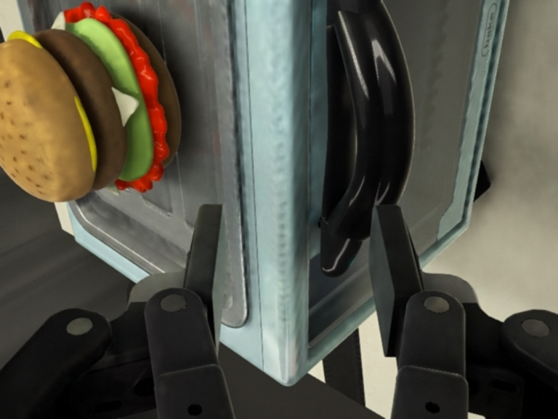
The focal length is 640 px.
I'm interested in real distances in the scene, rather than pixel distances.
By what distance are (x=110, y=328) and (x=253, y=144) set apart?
0.411 ft

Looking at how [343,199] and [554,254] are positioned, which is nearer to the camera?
[343,199]

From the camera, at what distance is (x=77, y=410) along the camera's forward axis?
0.133 metres

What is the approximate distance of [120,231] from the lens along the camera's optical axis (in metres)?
0.359

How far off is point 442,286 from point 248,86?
11.5cm

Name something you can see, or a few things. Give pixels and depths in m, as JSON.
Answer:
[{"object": "toy hamburger", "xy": [114, 118], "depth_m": 0.242}]

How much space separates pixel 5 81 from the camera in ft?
0.760

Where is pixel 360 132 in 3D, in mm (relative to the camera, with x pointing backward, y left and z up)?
(-211, -27, 25)

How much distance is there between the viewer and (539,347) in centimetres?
12.2

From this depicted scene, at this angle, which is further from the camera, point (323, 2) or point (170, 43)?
point (170, 43)

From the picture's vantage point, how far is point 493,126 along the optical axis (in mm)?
399

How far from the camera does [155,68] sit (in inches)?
9.88

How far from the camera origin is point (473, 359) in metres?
0.129

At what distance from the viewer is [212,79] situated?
254 mm

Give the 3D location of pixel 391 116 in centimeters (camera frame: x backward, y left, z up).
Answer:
(-20.9, -3.6, 3.0)

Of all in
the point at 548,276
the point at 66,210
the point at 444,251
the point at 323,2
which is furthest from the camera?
the point at 66,210

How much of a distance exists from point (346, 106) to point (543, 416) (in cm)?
12.7

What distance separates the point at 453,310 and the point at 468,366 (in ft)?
0.038
